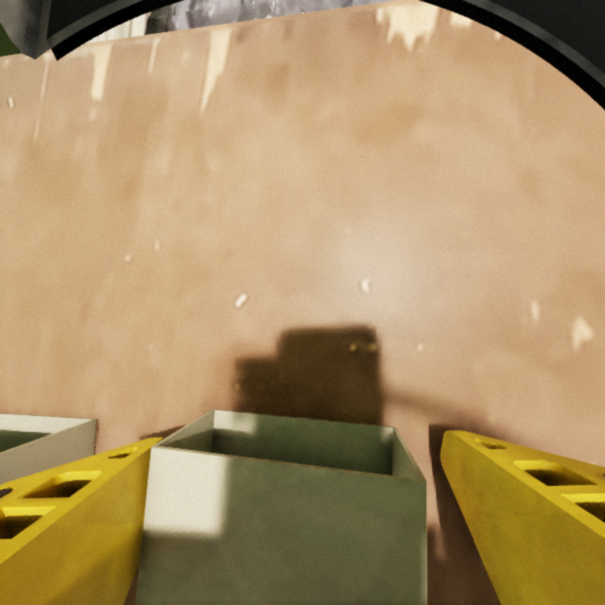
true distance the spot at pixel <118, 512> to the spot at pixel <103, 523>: 0.5 centimetres.
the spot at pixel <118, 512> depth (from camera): 6.5 centimetres.
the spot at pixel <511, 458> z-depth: 6.8 centimetres.
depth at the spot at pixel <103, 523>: 6.1 centimetres.
